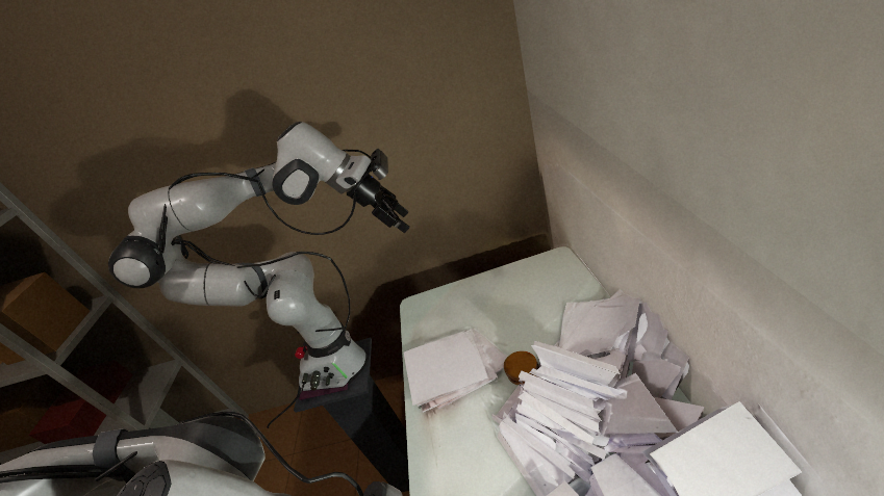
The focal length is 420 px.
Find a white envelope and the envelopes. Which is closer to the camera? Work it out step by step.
White envelope: pixel (716, 466), depth ≈ 68.3 cm
Envelopes: pixel (638, 406), depth ≈ 83.9 cm
Compare the depths: 68.3 < 83.9
Closer to the camera: white envelope
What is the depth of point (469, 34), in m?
1.316
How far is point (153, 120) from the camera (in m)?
1.368
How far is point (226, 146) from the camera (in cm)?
144.4
